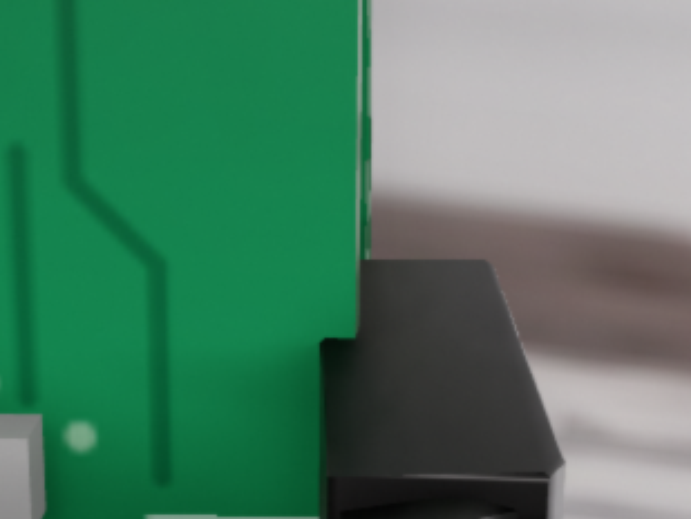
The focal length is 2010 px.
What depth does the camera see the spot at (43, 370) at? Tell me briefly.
Approximately 0.075 m.
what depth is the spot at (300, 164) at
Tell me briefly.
Around 0.073 m.
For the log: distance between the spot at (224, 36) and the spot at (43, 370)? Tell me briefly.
Around 0.015 m, point to point.
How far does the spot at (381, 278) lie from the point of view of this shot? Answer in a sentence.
It's about 0.081 m away.
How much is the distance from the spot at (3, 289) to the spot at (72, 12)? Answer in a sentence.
The distance is about 0.011 m.
